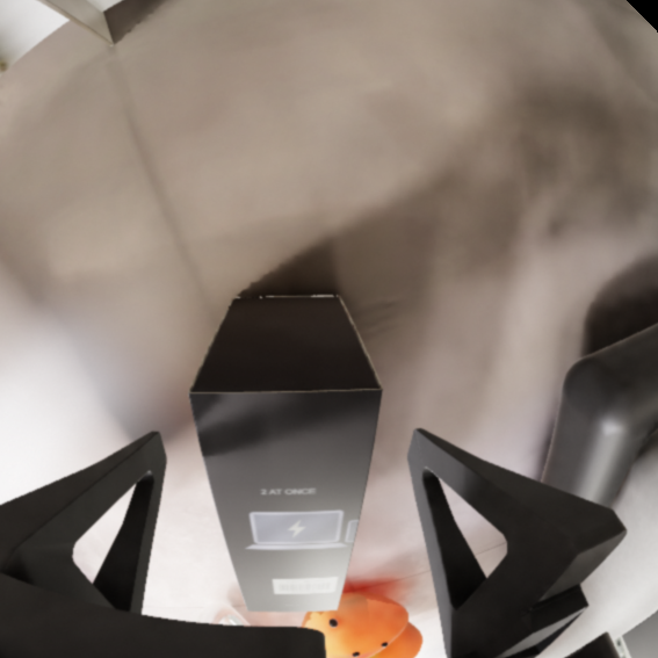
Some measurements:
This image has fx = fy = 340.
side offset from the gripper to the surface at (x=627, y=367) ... right 0.193 meters
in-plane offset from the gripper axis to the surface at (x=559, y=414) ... right 0.175 meters / down 0.028 meters
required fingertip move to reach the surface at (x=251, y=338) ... left 0.014 meters / up 0.025 meters / forward 0.037 meters
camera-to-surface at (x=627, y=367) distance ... 0.126 meters
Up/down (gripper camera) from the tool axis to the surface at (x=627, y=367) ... up
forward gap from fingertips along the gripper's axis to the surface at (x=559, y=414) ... 0.042 meters
